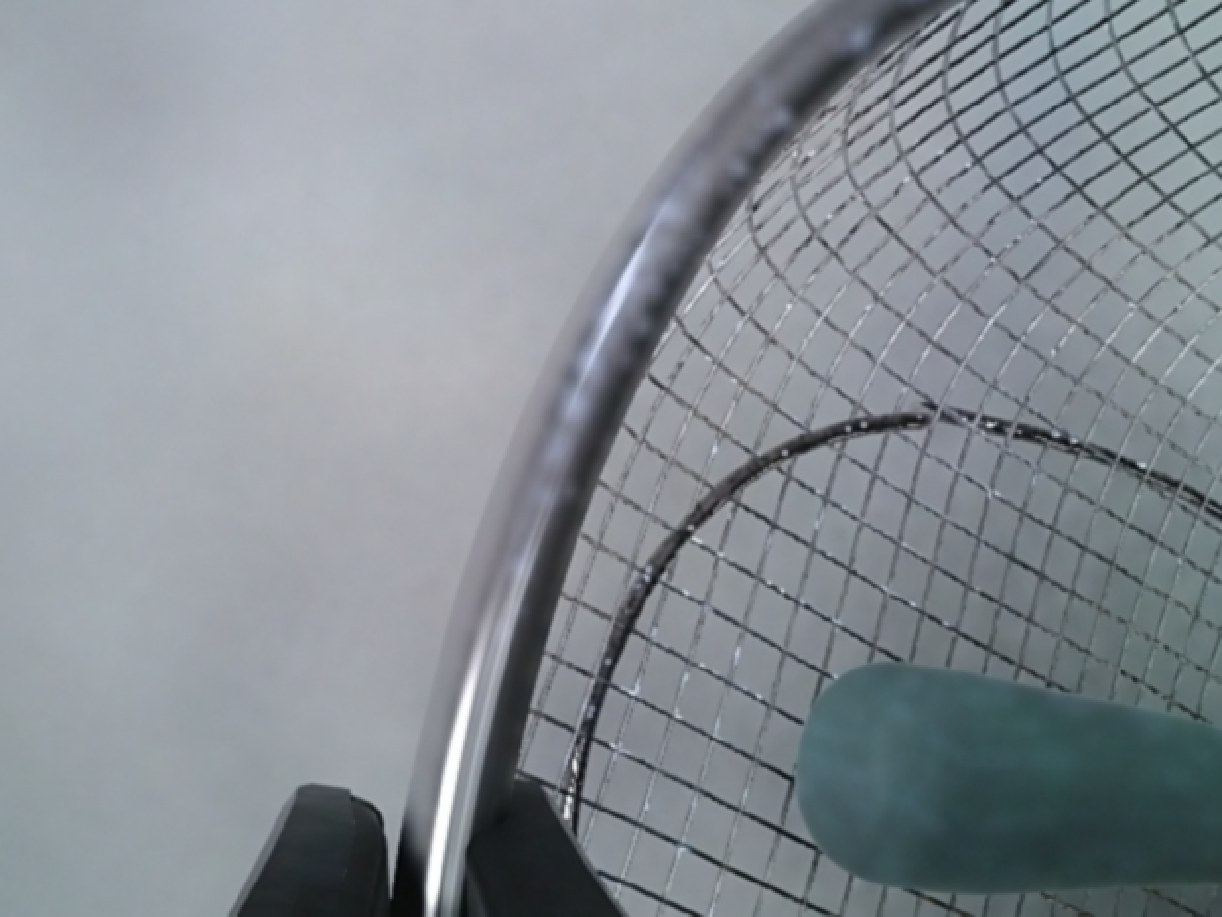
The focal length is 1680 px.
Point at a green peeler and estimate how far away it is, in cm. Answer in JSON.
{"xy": [958, 742], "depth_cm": 17.9}
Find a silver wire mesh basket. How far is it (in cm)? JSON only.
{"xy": [598, 371], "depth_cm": 11.5}
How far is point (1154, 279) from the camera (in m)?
0.313
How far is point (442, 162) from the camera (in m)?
0.237
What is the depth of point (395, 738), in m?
0.225
